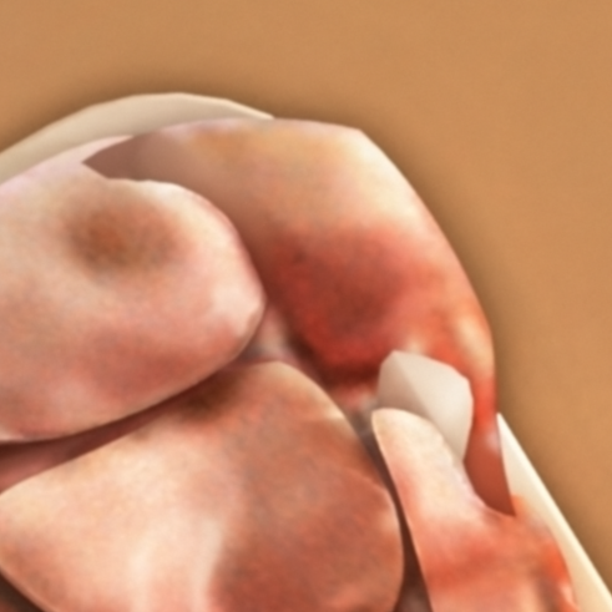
the spot at (33, 556) distance from viewpoint	519 mm
the spot at (226, 170) depth from viewpoint	548 mm
sensor-to-spot at (213, 223) distance	547 mm
lens-to-spot at (327, 186) distance	549 mm
